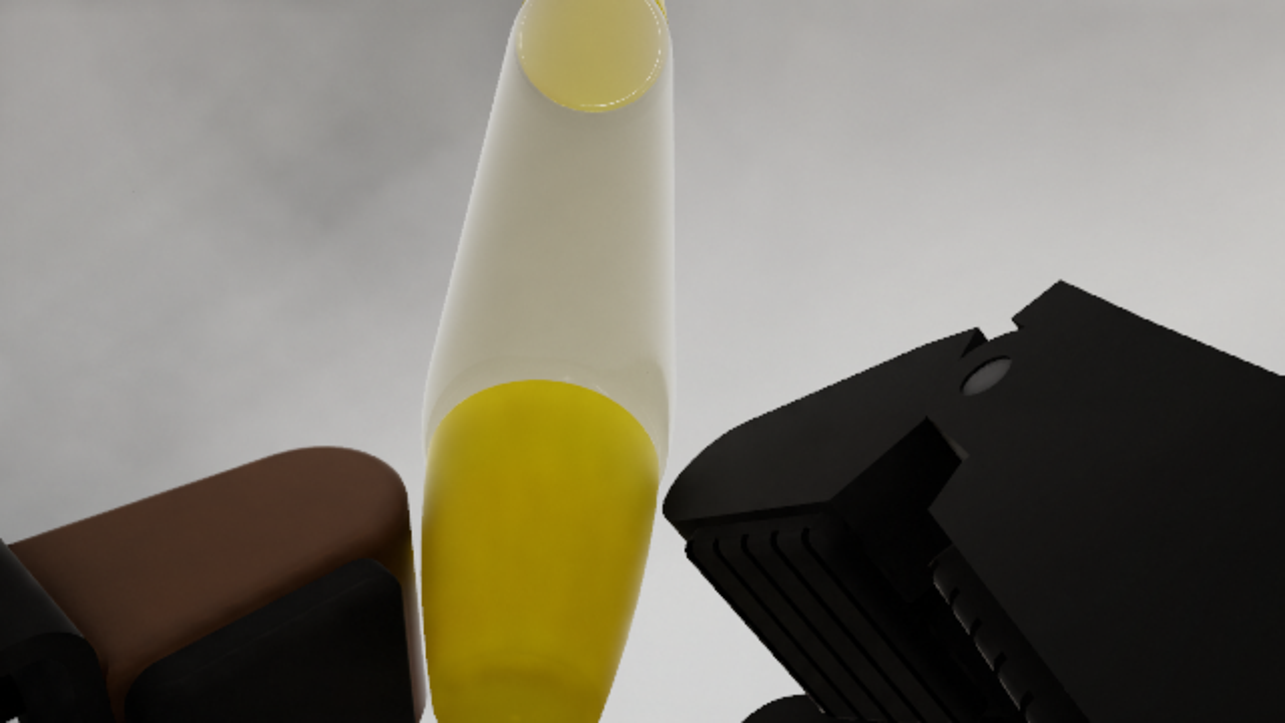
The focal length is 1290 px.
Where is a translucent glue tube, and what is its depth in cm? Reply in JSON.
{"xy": [597, 127], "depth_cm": 14.4}
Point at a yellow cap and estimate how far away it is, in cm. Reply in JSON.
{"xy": [551, 521], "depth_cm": 9.9}
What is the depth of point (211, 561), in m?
0.096
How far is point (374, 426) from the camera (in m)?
0.298
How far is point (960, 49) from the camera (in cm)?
23.6
